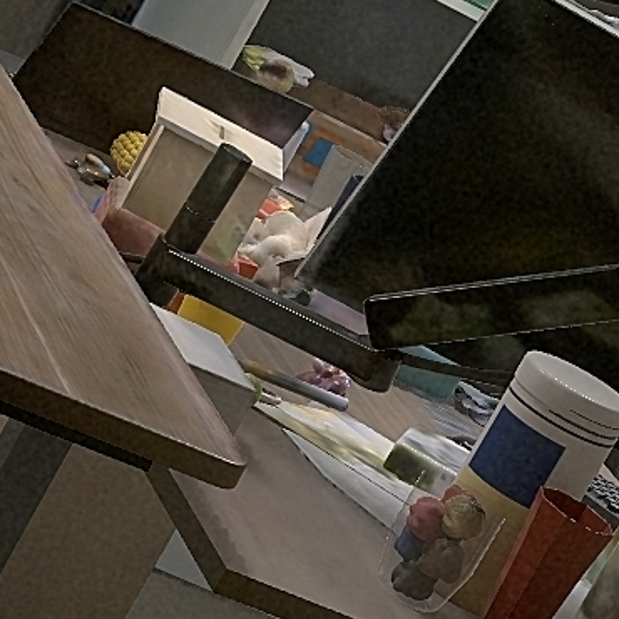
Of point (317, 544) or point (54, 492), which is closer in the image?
point (317, 544)

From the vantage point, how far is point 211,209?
3327 mm

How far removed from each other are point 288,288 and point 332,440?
0.403 m

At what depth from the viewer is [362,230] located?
131.06 inches

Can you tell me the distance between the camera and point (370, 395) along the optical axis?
3683 millimetres

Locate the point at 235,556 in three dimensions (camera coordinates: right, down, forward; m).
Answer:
(-0.063, 0.210, 2.932)

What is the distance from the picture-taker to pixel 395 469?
3.429 m

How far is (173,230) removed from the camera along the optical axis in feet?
10.948

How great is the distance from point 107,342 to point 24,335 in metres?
0.131

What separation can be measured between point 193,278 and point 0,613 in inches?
63.37

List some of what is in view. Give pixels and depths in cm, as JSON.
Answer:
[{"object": "red cup", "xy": [561, 527], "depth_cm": 299.3}]

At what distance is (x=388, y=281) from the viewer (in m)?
3.334

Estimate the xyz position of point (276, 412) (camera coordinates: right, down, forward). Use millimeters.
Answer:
(-32, 102, 3405)

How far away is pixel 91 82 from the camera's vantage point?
13.146 feet

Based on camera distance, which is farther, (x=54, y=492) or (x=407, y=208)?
(x=54, y=492)

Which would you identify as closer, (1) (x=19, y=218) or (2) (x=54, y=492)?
(1) (x=19, y=218)

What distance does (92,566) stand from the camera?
4836mm

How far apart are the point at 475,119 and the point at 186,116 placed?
0.381m
